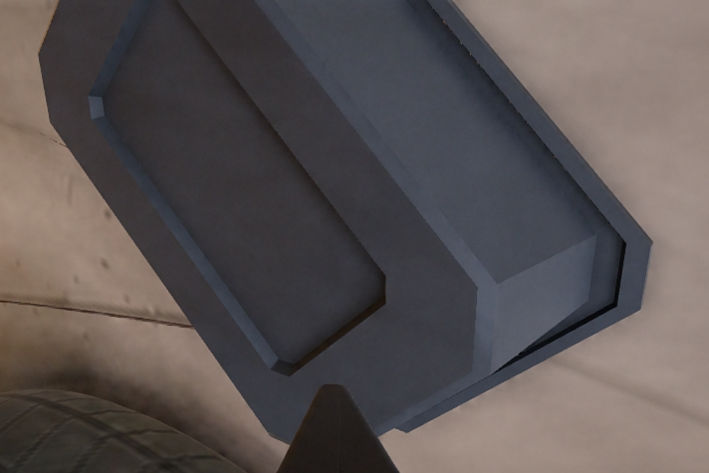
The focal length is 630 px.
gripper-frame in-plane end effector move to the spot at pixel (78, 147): Left 8cm, up 1cm.
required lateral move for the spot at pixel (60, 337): Left.
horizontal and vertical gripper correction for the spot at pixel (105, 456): Left 10cm, down 13cm.
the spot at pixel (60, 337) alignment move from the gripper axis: Left 16cm, down 15cm.
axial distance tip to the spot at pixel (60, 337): 23cm.
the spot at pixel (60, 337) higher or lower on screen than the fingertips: Higher.
